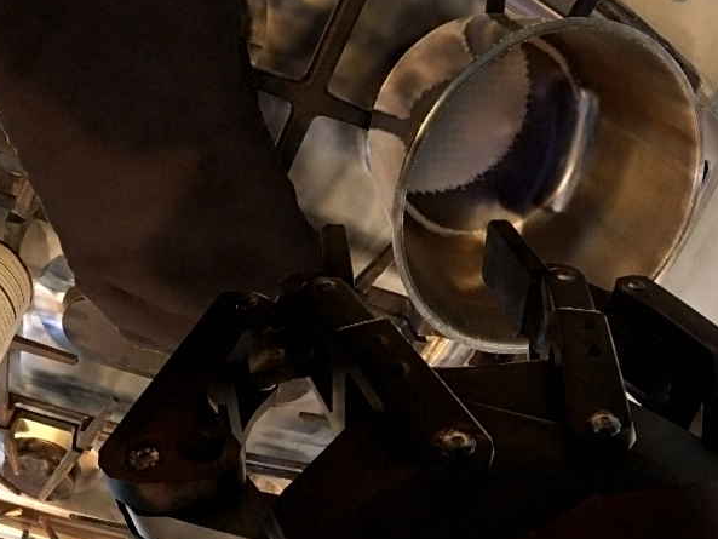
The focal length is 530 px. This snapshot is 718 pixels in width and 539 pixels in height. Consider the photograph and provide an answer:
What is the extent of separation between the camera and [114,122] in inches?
9.16

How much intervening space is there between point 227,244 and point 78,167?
0.090 m

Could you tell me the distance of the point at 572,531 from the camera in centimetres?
4.3

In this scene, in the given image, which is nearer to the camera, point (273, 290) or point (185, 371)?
point (185, 371)

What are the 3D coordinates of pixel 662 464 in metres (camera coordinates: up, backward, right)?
(-0.033, -0.076, 0.052)

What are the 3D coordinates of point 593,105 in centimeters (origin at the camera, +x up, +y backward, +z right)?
(10.2, -30.5, 15.1)

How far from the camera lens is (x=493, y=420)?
8.6cm

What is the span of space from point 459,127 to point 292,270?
0.427 ft

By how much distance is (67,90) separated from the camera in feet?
0.716

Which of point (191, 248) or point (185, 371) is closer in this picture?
point (185, 371)

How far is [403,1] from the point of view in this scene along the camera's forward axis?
32.5cm

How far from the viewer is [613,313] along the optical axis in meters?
0.124

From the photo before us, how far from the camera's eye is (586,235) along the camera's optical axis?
12.38 inches

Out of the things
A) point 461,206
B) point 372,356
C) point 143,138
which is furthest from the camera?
point 461,206

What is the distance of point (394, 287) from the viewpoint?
17.76 inches

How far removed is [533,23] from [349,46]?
0.161 m

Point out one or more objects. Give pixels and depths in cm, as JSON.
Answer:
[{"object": "brown oven mitt", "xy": [148, 224], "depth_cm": 25.9}]

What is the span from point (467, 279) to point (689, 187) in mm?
141
